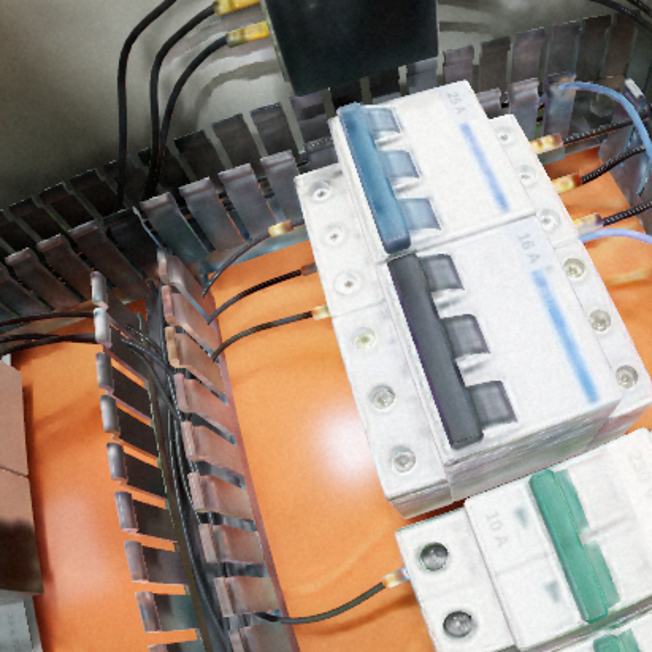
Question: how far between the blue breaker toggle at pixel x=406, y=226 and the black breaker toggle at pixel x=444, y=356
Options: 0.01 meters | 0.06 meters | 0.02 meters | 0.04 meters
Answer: 0.04 meters

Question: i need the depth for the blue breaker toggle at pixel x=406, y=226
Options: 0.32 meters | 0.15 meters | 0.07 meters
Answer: 0.15 meters

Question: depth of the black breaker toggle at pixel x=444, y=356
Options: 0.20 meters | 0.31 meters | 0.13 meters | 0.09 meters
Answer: 0.13 meters

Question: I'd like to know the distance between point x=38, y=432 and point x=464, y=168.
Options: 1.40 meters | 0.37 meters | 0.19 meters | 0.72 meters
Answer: 0.19 meters

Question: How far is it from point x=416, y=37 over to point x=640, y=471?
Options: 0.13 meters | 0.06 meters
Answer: 0.13 meters

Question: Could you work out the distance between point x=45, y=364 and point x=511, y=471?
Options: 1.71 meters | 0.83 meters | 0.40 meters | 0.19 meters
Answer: 0.19 meters

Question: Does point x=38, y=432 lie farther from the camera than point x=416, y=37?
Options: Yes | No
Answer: Yes

